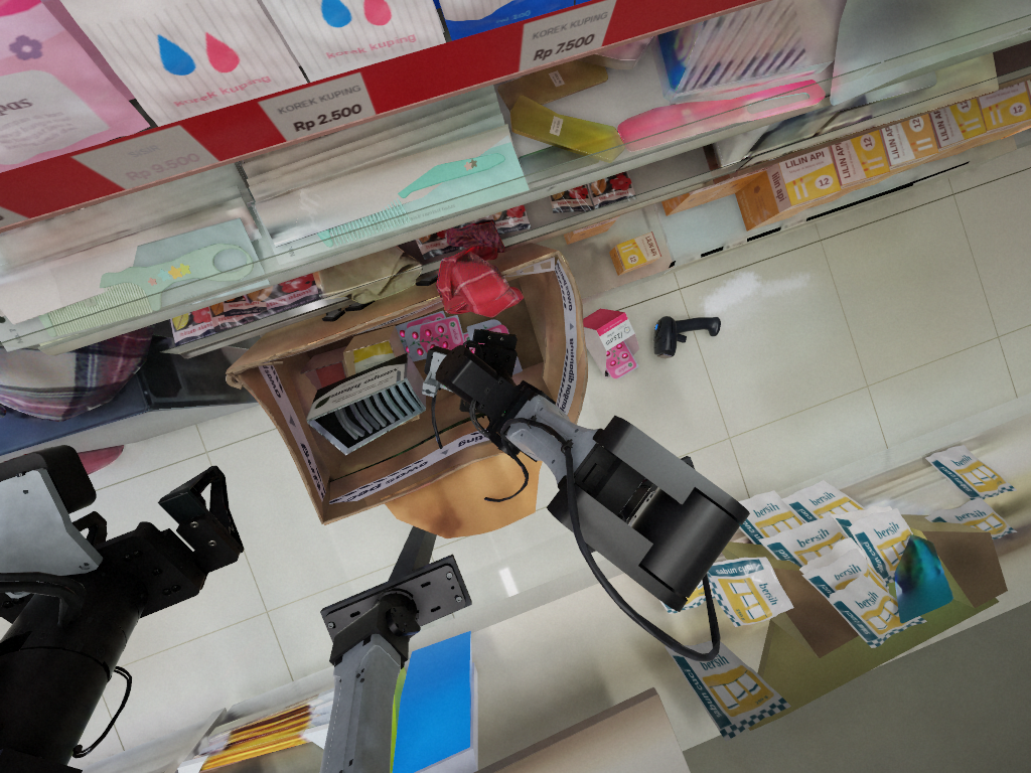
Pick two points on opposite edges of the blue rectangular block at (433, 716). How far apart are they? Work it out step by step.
Physical span: about 24.1 cm
Edge pixels: (431, 764), (437, 642)
Apparent span = sqrt((437 - 431)^2 + (764 - 642)^2) = 122 px
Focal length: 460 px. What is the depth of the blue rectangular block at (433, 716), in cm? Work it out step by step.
Depth = focal length * physical span / apparent span = 460 * 24.1 / 122 = 90.9 cm
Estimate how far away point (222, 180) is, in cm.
45.9
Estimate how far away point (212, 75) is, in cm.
26.7
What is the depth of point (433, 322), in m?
0.954
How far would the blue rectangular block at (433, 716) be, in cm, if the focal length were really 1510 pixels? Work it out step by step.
Depth = focal length * physical span / apparent span = 1510 * 24.1 / 122 = 298.3 cm
